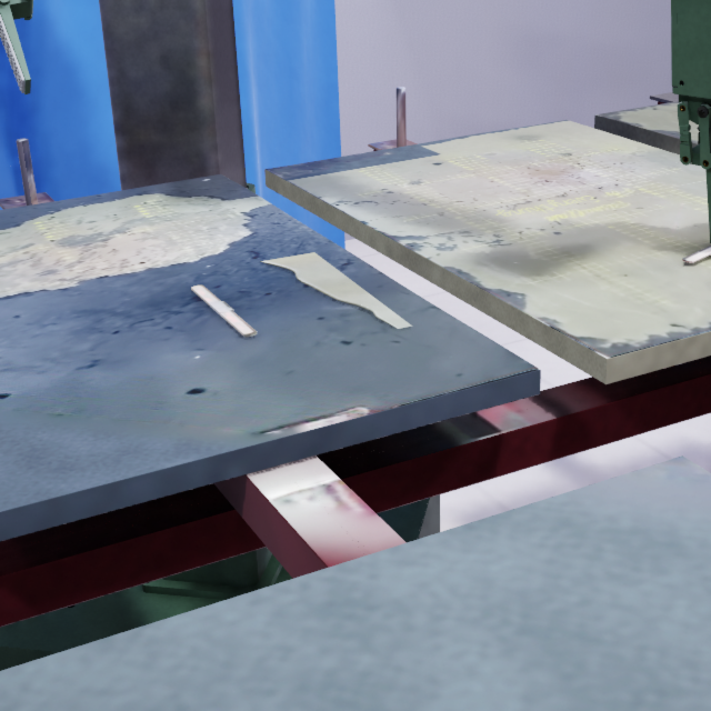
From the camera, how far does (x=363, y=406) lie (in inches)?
31.80

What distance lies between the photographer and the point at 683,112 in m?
1.033

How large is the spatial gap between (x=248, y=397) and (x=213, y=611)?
0.247 metres

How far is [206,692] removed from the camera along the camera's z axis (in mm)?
545

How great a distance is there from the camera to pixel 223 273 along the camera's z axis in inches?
41.70

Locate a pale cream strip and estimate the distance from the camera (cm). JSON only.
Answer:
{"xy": [308, 273], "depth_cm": 104.7}

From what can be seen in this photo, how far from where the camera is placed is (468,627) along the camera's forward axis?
1.909 feet

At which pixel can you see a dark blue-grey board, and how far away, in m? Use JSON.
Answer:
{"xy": [86, 389], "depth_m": 0.849}

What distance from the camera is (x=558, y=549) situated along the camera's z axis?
641mm

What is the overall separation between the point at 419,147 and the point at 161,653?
97.3 centimetres

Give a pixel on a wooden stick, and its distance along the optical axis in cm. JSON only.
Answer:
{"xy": [241, 326], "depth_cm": 93.7}

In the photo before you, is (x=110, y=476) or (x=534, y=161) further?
(x=534, y=161)

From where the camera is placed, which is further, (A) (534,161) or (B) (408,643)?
(A) (534,161)

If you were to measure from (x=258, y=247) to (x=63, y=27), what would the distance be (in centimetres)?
106.4

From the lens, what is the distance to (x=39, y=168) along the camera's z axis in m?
2.004

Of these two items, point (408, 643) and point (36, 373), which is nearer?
point (408, 643)

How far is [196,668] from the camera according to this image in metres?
0.561

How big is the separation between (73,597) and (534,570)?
318 millimetres

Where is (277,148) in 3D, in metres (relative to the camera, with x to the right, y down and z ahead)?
(-0.184, -0.486, 2.830)

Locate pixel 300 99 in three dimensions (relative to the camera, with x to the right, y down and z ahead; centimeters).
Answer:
(-13.3, -61.8, 291.2)
